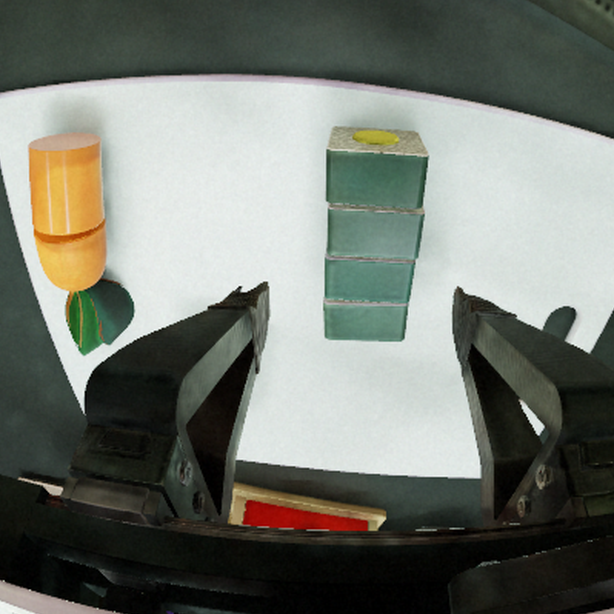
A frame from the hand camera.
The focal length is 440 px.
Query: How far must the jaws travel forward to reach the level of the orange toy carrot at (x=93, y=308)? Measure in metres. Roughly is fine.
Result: 0.05 metres.
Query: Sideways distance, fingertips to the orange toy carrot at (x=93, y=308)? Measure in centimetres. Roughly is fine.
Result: Left by 14 centimetres.
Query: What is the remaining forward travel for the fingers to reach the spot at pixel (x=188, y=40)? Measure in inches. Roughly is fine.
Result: 3 inches.
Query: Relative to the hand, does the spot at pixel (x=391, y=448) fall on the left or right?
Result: Right.
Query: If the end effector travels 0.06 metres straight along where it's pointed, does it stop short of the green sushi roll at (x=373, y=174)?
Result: No.
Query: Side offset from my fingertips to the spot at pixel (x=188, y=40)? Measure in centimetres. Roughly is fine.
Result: Left by 7 centimetres.
